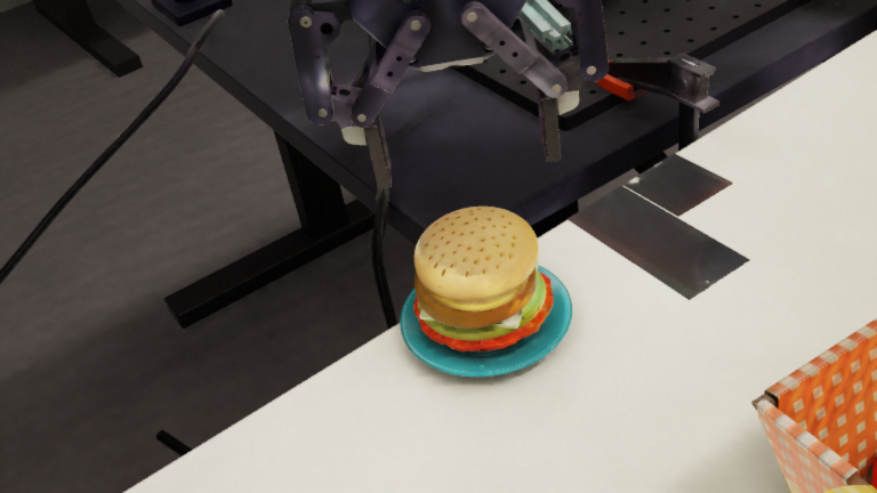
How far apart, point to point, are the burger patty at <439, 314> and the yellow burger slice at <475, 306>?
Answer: 2.3cm
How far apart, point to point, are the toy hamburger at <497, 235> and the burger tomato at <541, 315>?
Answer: 5.4cm
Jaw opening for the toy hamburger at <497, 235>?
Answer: 6.7cm
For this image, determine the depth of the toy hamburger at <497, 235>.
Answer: 52.7cm
